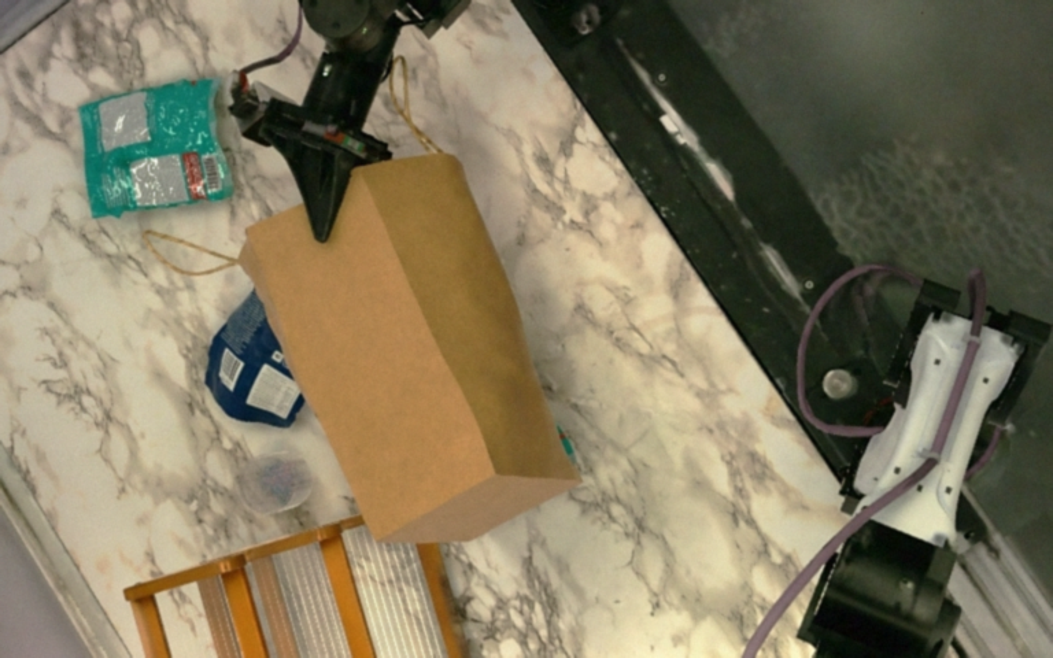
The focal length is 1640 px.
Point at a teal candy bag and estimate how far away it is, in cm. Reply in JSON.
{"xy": [170, 126], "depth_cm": 165.6}
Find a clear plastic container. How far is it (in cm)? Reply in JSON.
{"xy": [270, 483], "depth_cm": 160.0}
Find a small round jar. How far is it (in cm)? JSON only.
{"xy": [302, 474], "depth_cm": 162.1}
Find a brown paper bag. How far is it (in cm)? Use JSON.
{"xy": [421, 362], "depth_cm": 133.4}
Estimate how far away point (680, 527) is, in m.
1.577
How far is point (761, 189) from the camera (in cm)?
156.0
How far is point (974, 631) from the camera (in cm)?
153.3
